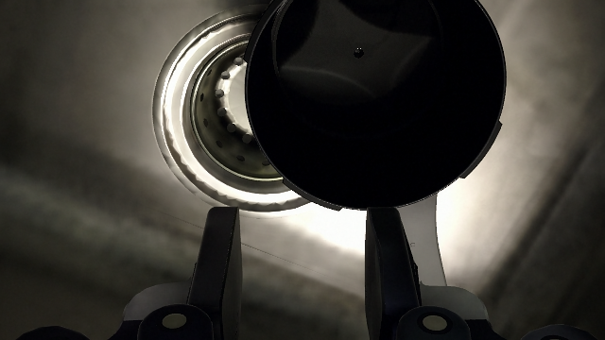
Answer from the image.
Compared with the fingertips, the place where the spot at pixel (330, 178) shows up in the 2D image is higher.
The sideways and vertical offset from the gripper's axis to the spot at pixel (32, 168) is 14.9 cm left and 8.8 cm down.
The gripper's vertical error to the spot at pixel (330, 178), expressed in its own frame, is 7.3 cm down.
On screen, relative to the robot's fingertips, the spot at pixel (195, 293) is lower.
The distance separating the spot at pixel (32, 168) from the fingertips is 27.4 cm.
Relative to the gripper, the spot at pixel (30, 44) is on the left.
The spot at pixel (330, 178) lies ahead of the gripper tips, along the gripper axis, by 17.1 cm.
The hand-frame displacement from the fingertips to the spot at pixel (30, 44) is 14.1 cm left, 2.0 cm down and 22.0 cm forward.
